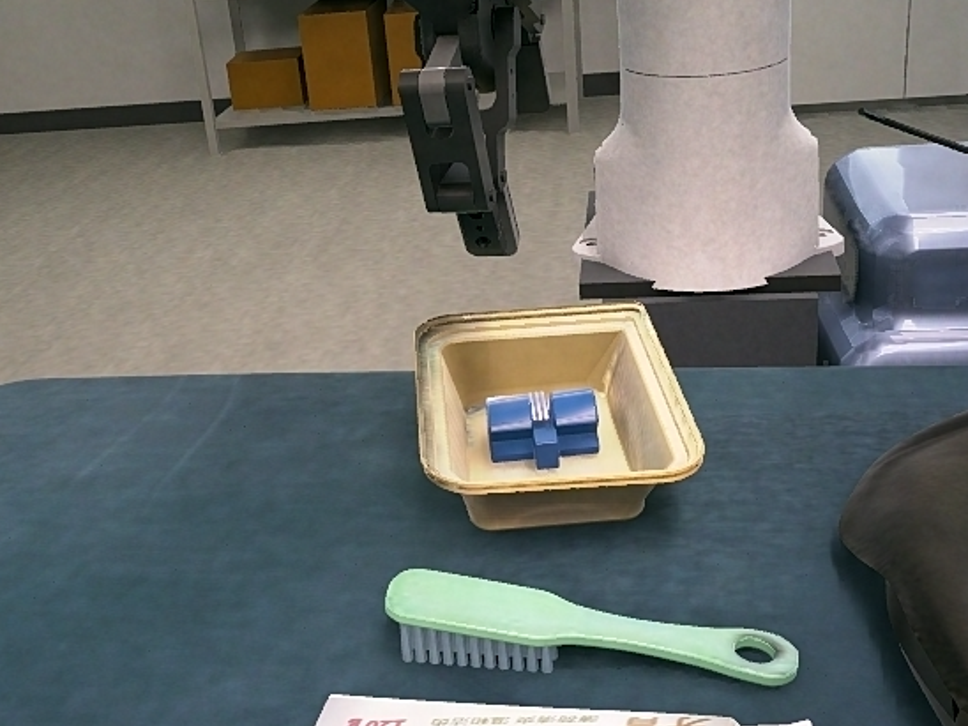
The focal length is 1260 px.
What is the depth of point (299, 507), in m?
0.645
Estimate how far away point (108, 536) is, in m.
0.639
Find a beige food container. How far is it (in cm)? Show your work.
Position in the image: (499, 493)
Opposite edges: (418, 427), (686, 405)
Apparent size = √((686 − 418)² + (427 − 405)²) = 269 px
Actual size ≈ 13.2 cm
Distance = focal length × actual size / apparent size = 1260 × 13.2 / 269 = 61.8 cm
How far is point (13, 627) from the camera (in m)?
0.575
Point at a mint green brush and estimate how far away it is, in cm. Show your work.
Position in the image: (417, 597)
Opposite edges: (386, 613), (794, 647)
Apparent size = √((794 − 386)² + (647 − 613)²) = 409 px
Actual size ≈ 16.3 cm
Distance = focal length × actual size / apparent size = 1260 × 16.3 / 409 = 50.2 cm
